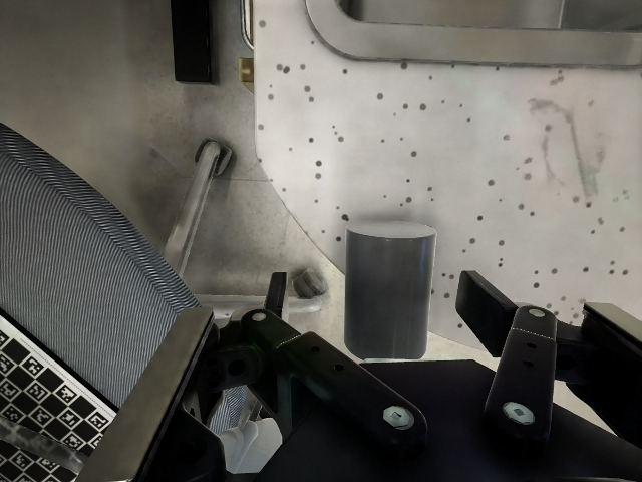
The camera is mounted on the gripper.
How far must the fingertips go to be at the metal rule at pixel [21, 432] in inches? 15.9 inches
gripper pushed 8.5 inches where it points... still short of the spot at pixel [116, 302]? Return a boolean. false
What is the up/down distance the TCP must travel in the tool frame to align with the spot at pixel [116, 302] in inches? down: 3.5 inches
